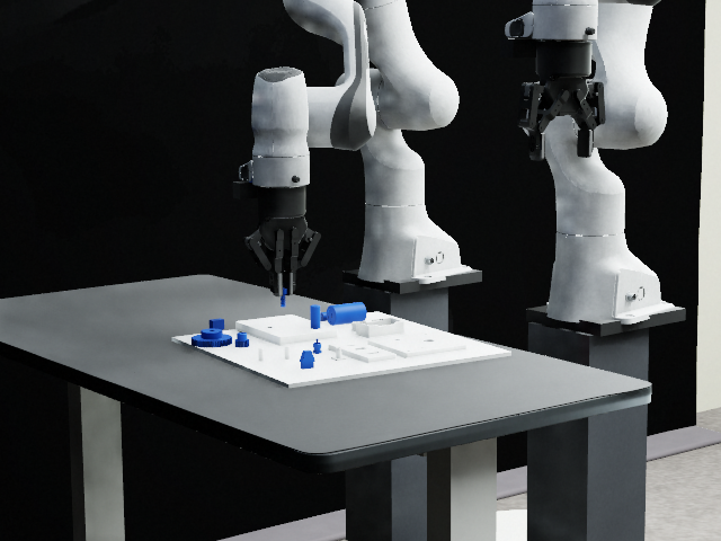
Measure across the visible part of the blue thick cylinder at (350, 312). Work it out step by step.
Actual span ≈ 6.5 cm
Endpoints: (326, 316), (366, 311)
Span in pixels = √((366 - 326)² + (316 - 311)²) = 40 px
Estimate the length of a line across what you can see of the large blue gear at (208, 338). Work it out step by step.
Actual span ≈ 6.2 cm
Endpoints: (191, 338), (231, 338)
Span in pixels = 231 - 191 = 40 px
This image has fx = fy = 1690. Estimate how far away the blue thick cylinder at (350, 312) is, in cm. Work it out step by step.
Distance = focal length · actual span / span in pixels = 1690 · 6.5 / 40 = 274.6 cm
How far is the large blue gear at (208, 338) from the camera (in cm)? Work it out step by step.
Distance = focal length · actual span / span in pixels = 1690 · 6.2 / 40 = 261.9 cm
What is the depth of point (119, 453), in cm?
312.3
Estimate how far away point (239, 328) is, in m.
2.721
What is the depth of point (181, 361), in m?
2.535
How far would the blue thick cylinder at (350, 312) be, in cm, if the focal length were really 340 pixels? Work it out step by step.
Distance = focal length · actual span / span in pixels = 340 · 6.5 / 40 = 55.2 cm
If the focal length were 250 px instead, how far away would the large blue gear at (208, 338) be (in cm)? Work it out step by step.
Distance = focal length · actual span / span in pixels = 250 · 6.2 / 40 = 38.8 cm
